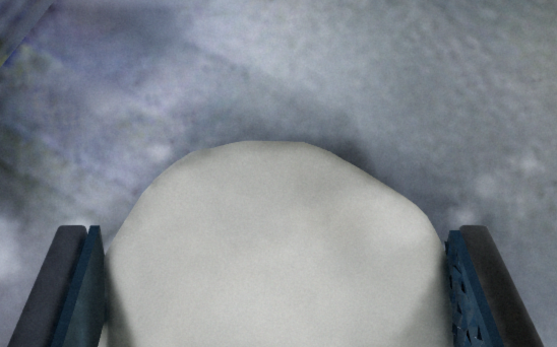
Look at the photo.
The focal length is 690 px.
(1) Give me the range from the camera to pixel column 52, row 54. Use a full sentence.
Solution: Pixel column 52, row 54 sits 7.1 inches from the camera.
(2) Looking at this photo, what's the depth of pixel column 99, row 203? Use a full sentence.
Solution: In this image, the depth of pixel column 99, row 203 is roughly 7.0 inches.
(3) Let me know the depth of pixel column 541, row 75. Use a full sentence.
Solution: Judging by eye, pixel column 541, row 75 is 7.2 inches from the camera.
